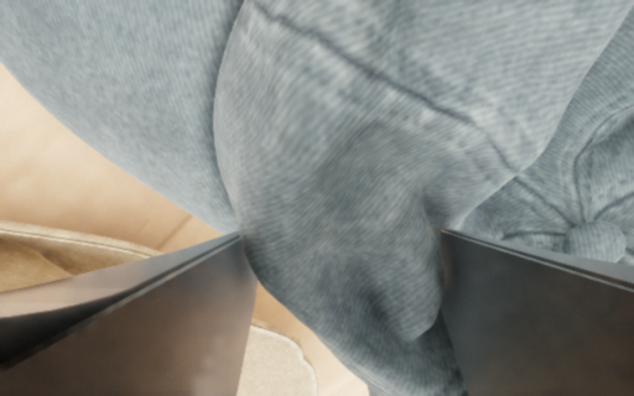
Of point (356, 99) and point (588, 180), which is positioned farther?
point (588, 180)

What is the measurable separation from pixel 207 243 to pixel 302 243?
0.02 meters

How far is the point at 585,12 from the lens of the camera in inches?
2.52

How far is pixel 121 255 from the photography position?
0.16 m

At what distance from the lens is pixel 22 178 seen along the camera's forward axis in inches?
6.94

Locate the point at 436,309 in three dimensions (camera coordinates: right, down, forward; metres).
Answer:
(0.026, 0.024, 0.084)

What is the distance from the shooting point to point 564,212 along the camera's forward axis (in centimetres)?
11.6

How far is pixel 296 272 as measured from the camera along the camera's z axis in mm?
75

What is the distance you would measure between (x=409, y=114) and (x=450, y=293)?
45 mm

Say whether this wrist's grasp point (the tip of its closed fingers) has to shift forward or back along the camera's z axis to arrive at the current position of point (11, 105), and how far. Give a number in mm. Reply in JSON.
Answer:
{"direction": "forward", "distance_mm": 61}

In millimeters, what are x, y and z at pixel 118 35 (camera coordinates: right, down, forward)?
(-43, -36, 85)

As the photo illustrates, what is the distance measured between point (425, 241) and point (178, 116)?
63mm

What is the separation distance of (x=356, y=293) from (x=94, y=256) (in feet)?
0.45

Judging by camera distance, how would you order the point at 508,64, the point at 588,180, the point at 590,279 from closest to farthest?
the point at 590,279, the point at 508,64, the point at 588,180

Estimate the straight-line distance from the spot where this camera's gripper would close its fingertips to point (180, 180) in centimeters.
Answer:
4.8

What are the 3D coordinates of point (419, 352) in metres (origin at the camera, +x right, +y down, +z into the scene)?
(0.024, 0.036, 0.092)

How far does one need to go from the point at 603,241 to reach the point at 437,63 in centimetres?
7.8

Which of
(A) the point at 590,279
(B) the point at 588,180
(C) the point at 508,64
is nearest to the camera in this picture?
(A) the point at 590,279

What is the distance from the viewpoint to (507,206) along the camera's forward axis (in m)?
0.12

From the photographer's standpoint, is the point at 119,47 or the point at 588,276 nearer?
the point at 588,276

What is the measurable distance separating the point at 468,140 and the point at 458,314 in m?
0.04

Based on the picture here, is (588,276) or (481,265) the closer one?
(588,276)

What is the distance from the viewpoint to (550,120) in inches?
2.82

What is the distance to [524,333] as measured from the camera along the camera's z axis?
0.192 feet

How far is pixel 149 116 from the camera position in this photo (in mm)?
95

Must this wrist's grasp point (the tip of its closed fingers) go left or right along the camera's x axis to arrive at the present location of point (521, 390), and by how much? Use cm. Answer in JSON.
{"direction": "right", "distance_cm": 2.5}

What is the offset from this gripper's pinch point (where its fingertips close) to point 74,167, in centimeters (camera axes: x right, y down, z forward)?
(-11.6, -2.5, 7.4)
